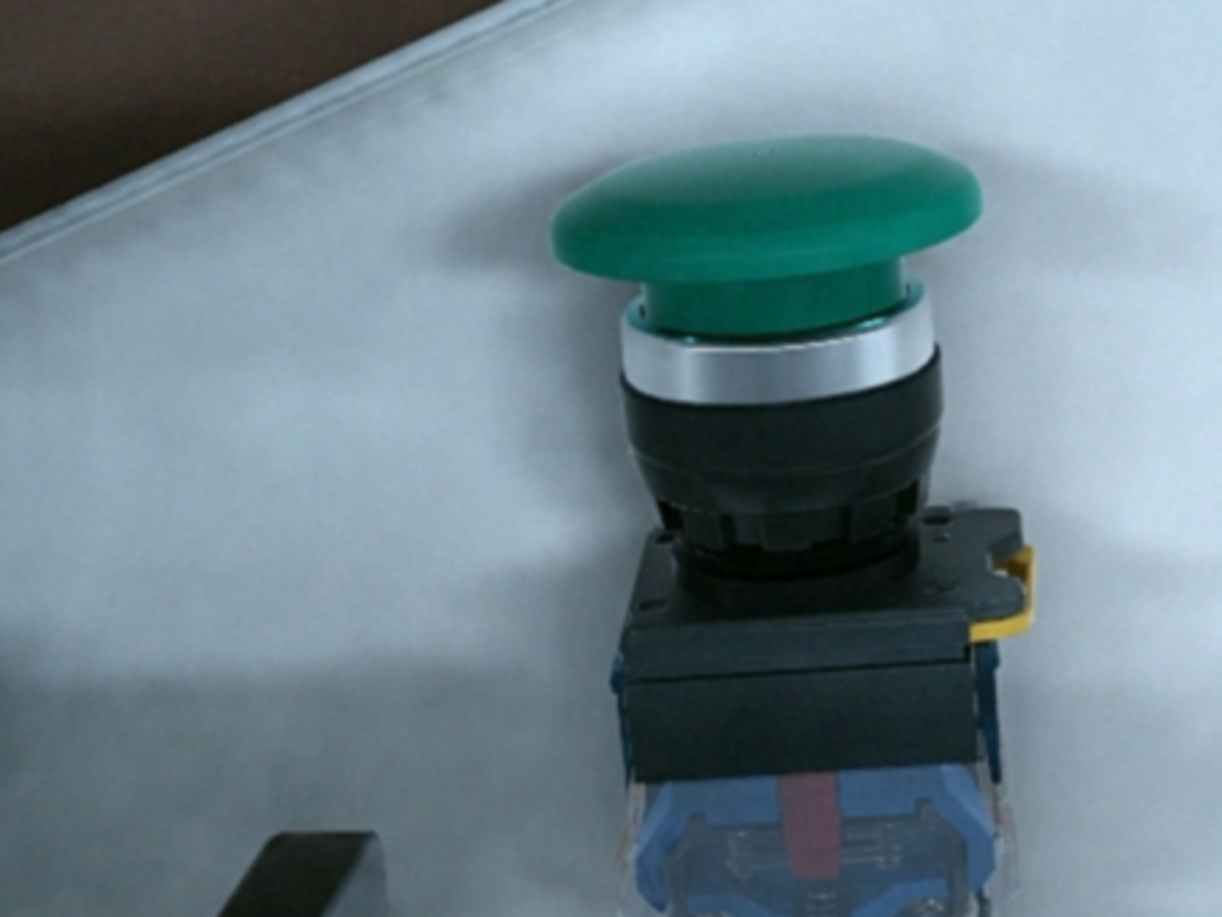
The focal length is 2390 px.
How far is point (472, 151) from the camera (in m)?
0.23
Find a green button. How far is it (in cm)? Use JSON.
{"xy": [828, 719], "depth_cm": 21.3}
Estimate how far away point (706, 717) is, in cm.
21.3
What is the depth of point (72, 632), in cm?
24.4
